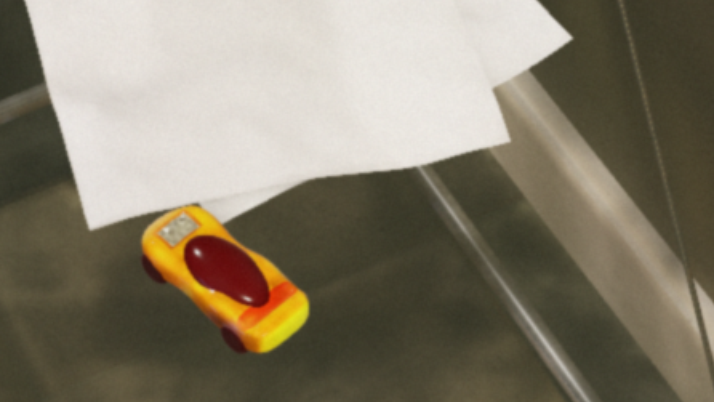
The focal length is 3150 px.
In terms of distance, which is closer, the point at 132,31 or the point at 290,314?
the point at 290,314

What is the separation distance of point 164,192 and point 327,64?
0.089 metres

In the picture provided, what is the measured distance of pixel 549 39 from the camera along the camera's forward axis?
1.236m

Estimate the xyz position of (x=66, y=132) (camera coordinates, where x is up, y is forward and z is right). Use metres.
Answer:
(0.026, 1.208, -0.112)

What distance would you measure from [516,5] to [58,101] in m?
0.186

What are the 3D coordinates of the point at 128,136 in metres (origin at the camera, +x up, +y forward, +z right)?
(0.025, 1.206, -0.087)

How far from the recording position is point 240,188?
1.192 meters

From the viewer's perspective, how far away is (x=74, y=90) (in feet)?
4.007

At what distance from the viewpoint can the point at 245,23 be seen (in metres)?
1.240

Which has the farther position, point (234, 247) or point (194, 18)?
point (194, 18)

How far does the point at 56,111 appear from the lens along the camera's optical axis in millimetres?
1214

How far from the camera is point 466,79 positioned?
1.225 meters

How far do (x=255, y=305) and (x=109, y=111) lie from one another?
113 mm

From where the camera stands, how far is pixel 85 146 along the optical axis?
120.3 cm

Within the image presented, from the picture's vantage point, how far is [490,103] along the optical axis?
3.996 ft

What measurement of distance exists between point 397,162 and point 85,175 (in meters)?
0.120
